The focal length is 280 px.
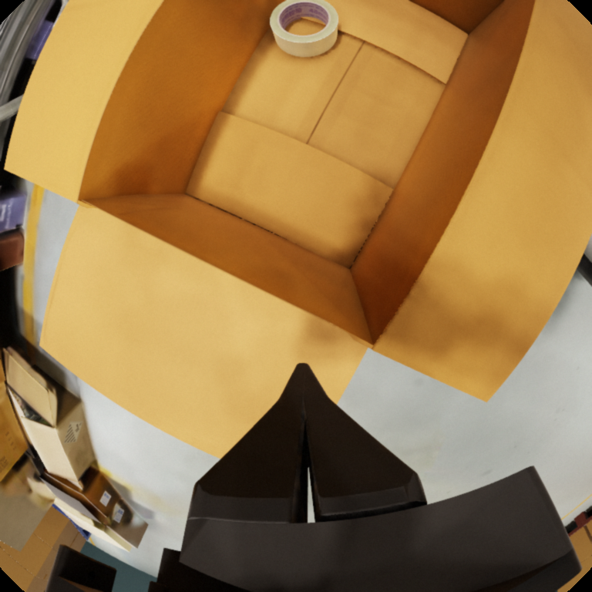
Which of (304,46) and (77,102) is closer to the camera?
(77,102)

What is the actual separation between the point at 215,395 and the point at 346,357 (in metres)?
0.119

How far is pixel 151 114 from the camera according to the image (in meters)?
0.239

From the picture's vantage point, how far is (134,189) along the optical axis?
293mm

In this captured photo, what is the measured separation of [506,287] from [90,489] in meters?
1.527

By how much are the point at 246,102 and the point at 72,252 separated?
35.1 centimetres

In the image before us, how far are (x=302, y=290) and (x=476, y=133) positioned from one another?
225 mm

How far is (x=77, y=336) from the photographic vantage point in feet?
0.702

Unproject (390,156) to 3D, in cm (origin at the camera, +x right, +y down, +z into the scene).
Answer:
(15.1, -22.4, 38.7)

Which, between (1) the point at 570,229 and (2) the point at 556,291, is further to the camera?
(2) the point at 556,291

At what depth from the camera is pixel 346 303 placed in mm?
291

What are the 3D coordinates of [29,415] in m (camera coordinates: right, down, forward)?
(-1.052, 0.470, 0.655)

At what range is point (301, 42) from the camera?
28.7cm

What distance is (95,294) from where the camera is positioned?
21.4cm

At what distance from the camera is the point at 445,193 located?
0.210 meters

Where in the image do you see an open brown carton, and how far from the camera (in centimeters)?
[66, 459], 61.8 centimeters

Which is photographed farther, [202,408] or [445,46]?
[445,46]

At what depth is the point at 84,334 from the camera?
214 mm
